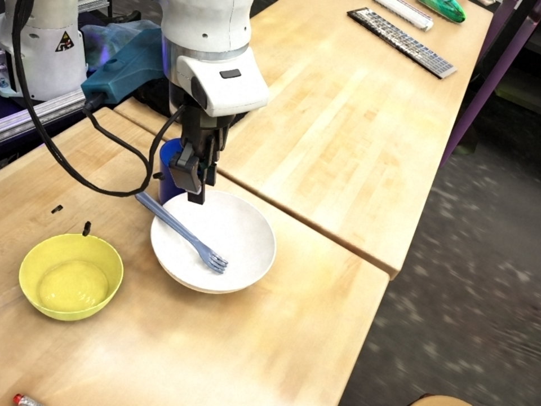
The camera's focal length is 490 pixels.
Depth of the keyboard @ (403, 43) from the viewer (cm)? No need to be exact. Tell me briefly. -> About 144 cm from the camera.
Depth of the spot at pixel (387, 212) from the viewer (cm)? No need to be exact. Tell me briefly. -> About 94 cm from the camera.
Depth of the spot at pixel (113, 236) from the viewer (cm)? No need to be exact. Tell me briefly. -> About 74 cm from the camera.
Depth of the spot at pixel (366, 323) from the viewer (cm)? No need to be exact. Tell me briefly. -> About 76 cm from the camera.
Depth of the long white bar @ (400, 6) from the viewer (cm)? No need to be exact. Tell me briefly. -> About 160 cm from the camera.
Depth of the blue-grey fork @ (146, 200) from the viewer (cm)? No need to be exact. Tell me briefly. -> About 68 cm from the camera.
